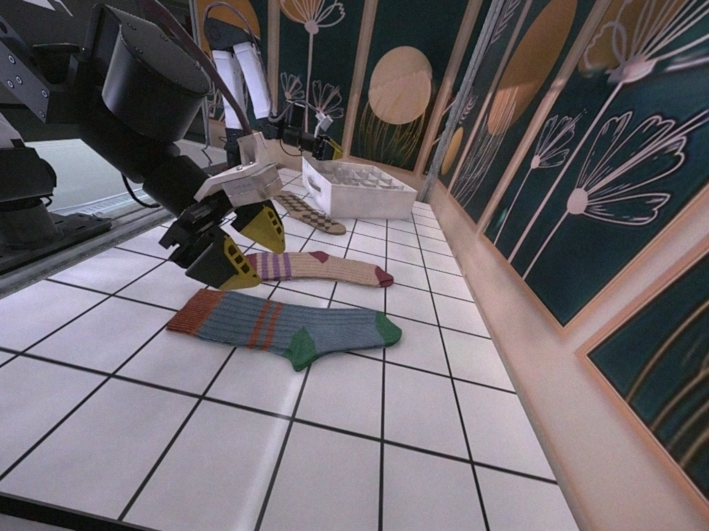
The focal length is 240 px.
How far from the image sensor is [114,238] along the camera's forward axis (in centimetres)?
45.9

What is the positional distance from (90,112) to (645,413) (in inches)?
21.65

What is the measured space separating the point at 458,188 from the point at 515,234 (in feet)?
1.302

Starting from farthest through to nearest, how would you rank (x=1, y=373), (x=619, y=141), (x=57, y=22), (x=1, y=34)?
(x=619, y=141), (x=1, y=373), (x=57, y=22), (x=1, y=34)

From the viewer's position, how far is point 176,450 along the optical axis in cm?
21.5

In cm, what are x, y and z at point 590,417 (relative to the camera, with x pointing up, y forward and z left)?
(-16.3, 25.3, -25.2)

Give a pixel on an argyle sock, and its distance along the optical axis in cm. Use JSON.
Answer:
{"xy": [325, 225], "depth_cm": 64.8}

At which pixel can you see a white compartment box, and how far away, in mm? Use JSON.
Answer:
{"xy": [330, 187], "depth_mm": 665}

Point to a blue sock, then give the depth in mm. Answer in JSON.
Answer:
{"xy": [272, 349], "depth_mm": 313}

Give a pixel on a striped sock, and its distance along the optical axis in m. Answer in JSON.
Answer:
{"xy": [322, 264], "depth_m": 0.491}

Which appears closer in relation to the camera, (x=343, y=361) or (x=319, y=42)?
(x=343, y=361)

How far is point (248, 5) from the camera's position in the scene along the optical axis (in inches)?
34.67

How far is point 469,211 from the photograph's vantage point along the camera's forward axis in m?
0.667

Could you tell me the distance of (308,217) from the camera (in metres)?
0.670

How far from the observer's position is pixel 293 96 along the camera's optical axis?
1.014 metres

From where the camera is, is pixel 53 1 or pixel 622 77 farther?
pixel 622 77

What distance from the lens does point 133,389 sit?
248mm

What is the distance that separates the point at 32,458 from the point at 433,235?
830 millimetres

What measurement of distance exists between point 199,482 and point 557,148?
634 millimetres

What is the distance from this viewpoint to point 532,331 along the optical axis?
354 mm

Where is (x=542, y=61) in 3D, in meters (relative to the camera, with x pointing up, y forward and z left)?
(0.424, 0.491, -0.391)
